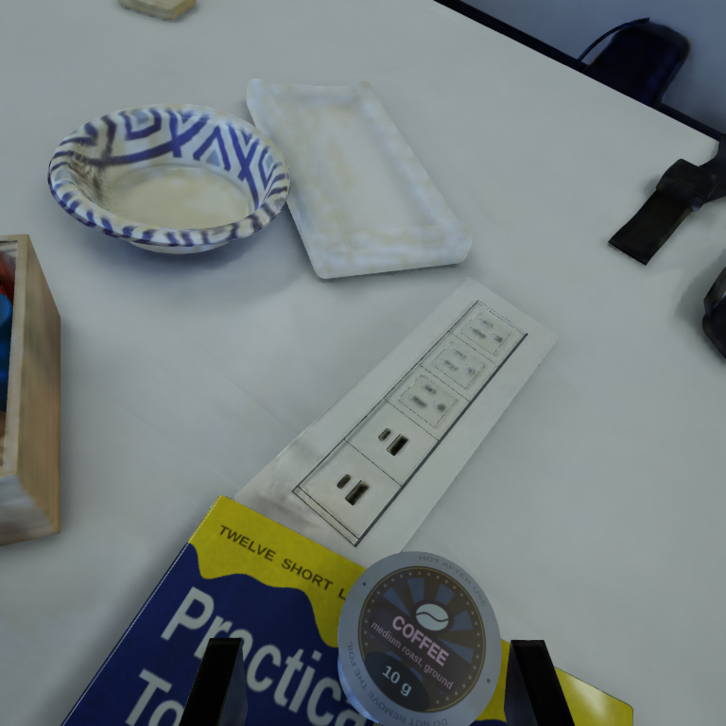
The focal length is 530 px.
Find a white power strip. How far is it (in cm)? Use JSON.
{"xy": [470, 363], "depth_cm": 34.5}
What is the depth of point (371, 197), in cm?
40.4
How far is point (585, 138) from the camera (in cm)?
57.3
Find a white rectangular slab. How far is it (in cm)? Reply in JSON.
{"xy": [381, 186], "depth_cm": 41.5}
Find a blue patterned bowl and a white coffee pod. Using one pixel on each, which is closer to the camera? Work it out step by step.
Blue patterned bowl: at (131, 189), depth ≈ 38.3 cm
White coffee pod: at (396, 627), depth ≈ 16.0 cm
Depths: 16.0 < 38.3
Answer: white coffee pod
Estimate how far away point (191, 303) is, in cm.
33.4
